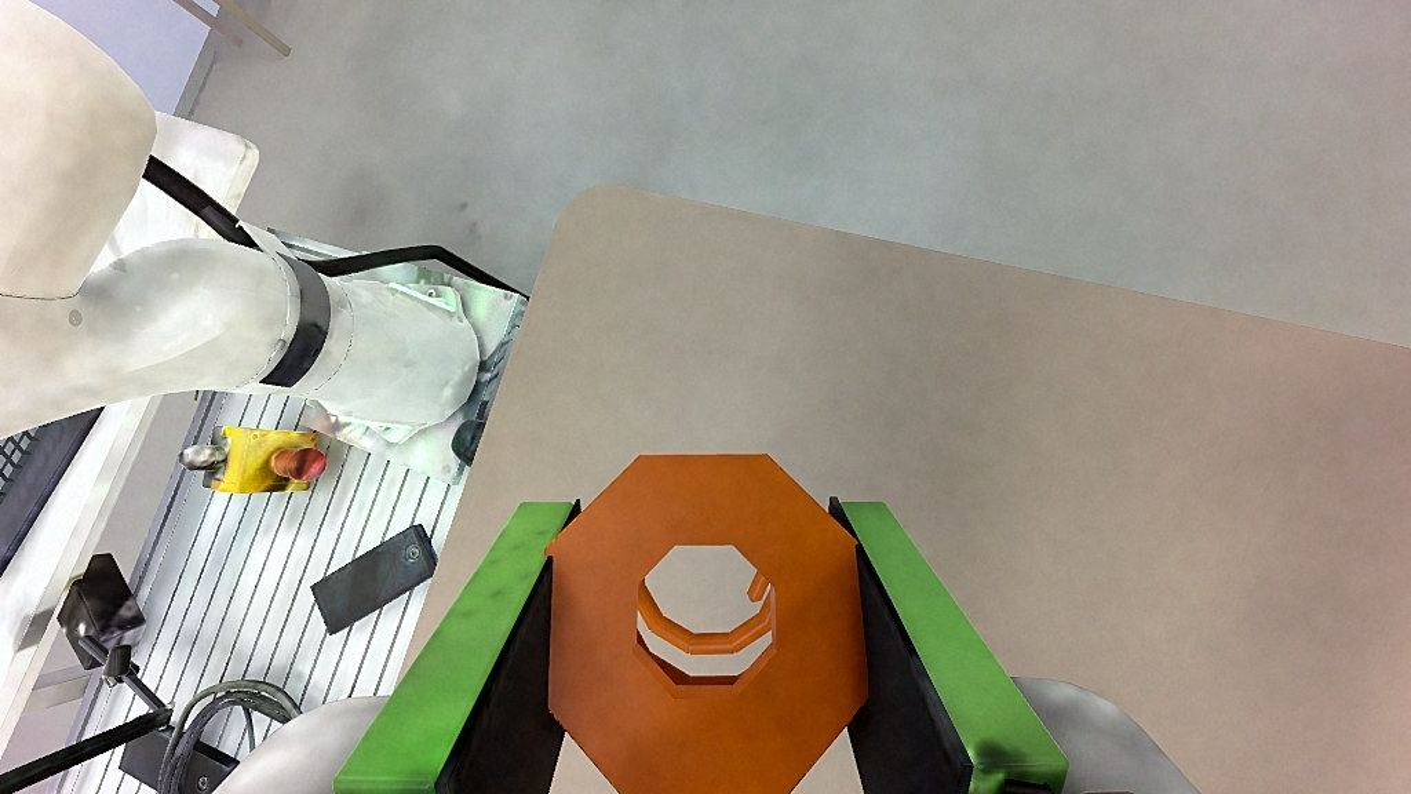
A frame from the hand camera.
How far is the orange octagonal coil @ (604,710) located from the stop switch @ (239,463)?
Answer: approx. 27.1 inches
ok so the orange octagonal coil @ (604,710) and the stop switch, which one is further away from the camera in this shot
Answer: the stop switch
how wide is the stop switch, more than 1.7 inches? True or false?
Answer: true
